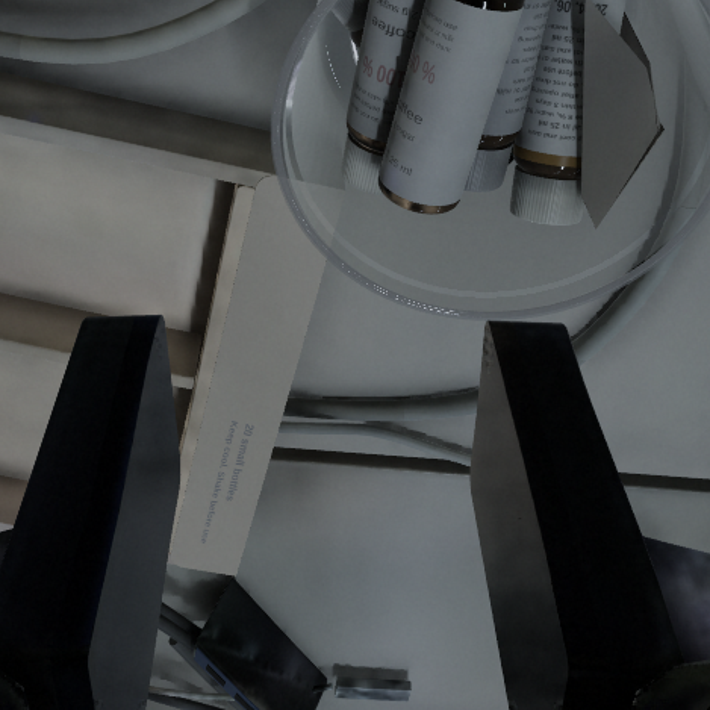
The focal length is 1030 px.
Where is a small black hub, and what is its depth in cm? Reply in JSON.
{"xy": [258, 642], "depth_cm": 50.7}
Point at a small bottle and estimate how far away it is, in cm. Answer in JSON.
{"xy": [447, 102], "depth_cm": 25.8}
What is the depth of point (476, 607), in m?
0.507
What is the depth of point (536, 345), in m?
0.090
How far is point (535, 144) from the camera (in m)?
0.287
